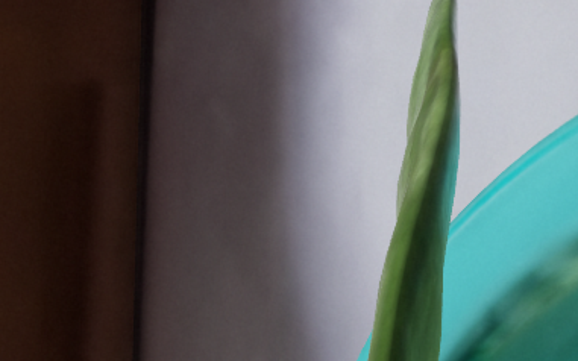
Depth estimate for point (439, 331), please. Answer in a sentence.
Answer:
I'd estimate 13.1 cm.
Q: distance between point (387, 219) and point (11, 211)? Tell me briefly.
Answer:
Best guess: 25.4 cm.
Give me the depth of point (245, 247). Tell me briefly.
Answer:
About 60.6 cm.
Is point (113, 128) at less than 100 cm from the camera?
Answer:
Yes.
Pick the nearer of point (298, 285) and point (460, 326). Tell me briefly.
Answer:
Closer: point (460, 326)
Let me know the depth of point (11, 211). Answer in a sentence.
Answer:
I'd estimate 64.5 cm.
Find the distance between point (387, 219) and the camera. Tell me briefly.
Answer:
Depth: 50.3 cm.
